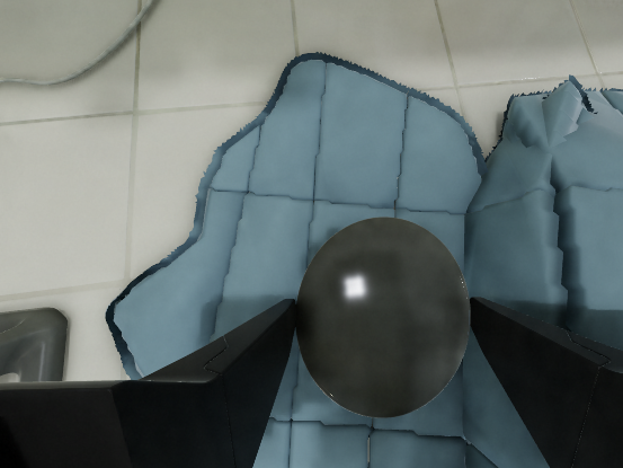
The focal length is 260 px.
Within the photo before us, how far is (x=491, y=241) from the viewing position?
11.9 cm

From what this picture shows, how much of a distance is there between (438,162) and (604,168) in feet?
0.257

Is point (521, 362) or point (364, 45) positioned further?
point (364, 45)

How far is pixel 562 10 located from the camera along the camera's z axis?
17.3 centimetres

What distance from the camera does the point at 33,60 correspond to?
21.9 centimetres

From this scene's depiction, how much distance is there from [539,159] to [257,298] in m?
0.162

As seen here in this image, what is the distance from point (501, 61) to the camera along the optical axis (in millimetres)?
172

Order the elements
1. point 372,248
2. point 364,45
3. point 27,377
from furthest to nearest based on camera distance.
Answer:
1. point 364,45
2. point 27,377
3. point 372,248

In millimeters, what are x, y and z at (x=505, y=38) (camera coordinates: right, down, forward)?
(151, -150, 175)

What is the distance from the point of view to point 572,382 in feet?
0.169

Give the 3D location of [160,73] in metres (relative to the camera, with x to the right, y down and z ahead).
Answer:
(-0.098, -0.111, 0.205)

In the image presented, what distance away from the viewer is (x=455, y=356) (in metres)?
0.093

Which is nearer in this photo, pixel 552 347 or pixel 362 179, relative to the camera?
pixel 552 347

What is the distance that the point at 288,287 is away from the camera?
15.3 cm

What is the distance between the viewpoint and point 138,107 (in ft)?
0.662

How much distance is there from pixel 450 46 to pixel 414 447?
260mm

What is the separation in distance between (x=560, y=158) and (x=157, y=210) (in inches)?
8.74

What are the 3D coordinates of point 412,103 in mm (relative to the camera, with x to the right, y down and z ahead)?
(71, -88, 166)

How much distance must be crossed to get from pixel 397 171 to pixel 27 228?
0.224 metres

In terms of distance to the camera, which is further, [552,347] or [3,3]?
[3,3]

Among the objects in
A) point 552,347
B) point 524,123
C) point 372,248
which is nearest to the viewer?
point 552,347

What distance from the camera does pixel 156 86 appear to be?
0.667 feet

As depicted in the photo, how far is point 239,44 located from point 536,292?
0.240 m
